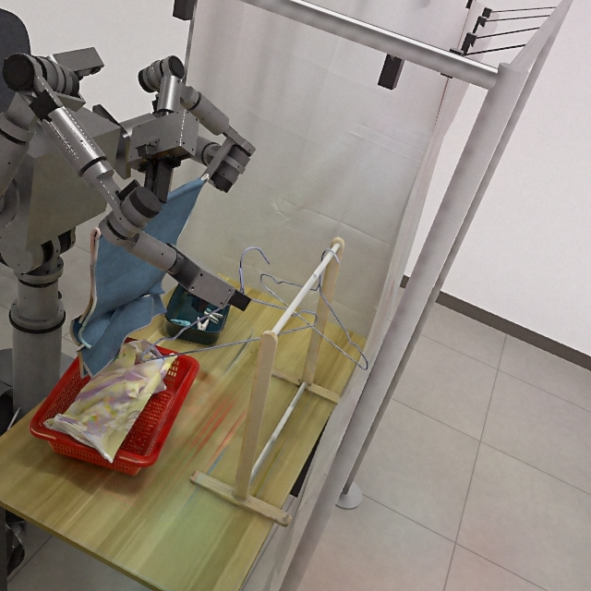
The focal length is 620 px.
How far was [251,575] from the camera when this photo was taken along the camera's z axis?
6.609 ft

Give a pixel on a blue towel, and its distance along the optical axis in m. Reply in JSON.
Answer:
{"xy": [122, 294], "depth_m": 1.232}

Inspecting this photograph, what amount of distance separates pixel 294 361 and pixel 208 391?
0.29 metres

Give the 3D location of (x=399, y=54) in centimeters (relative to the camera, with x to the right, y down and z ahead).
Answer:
(7.8, -18.1, 46.8)

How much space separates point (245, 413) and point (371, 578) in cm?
94.2

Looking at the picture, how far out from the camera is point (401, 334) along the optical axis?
22.54 inches

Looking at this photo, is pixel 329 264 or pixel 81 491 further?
pixel 329 264

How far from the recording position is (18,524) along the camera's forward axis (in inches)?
72.05

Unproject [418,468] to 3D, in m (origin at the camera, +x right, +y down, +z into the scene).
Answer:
(0.509, 0.714, 2.573)

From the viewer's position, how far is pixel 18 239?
4.621 ft

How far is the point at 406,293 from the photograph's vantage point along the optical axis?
55.4cm

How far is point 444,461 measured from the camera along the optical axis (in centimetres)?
264.4

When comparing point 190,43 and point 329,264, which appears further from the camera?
point 190,43

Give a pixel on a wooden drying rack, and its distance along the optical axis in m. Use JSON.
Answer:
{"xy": [233, 495], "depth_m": 1.341}

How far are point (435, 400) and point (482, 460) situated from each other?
36.4 cm

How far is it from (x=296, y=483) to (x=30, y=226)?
4.446ft

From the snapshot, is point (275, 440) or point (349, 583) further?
point (349, 583)

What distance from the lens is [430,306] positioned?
1859mm

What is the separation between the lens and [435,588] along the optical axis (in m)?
2.14
